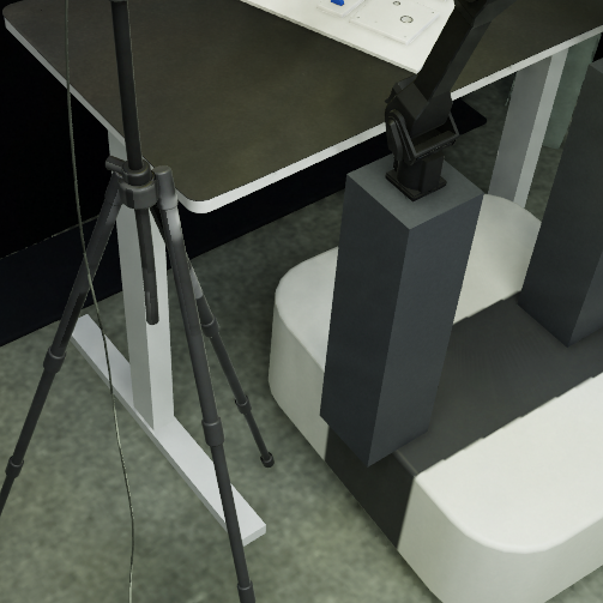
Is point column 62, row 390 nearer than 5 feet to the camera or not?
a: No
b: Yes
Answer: a
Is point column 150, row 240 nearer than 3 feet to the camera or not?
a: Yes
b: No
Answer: b
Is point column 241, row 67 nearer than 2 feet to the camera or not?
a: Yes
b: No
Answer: b
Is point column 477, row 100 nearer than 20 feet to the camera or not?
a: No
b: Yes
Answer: b
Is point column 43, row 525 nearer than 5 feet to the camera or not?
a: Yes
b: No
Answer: b
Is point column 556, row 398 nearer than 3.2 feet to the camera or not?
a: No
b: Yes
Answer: a
